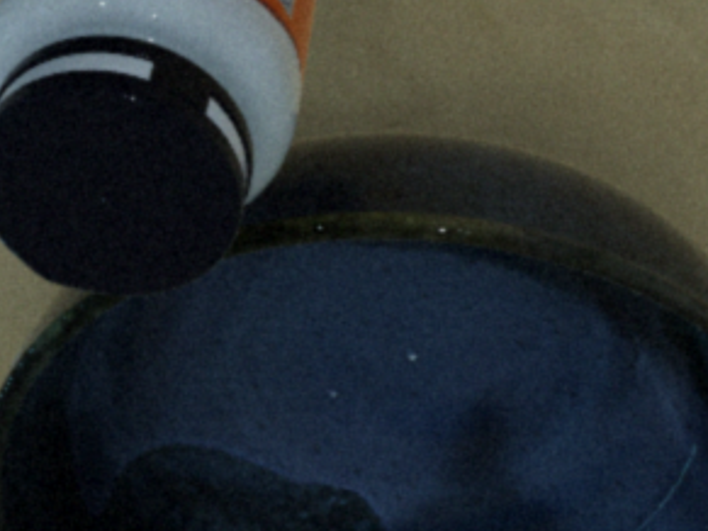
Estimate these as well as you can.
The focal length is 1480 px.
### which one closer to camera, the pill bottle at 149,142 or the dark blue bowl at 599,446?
The pill bottle

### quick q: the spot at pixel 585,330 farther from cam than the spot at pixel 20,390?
Yes

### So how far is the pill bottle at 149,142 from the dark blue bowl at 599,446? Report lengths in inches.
8 in

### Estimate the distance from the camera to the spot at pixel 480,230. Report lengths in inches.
11 in

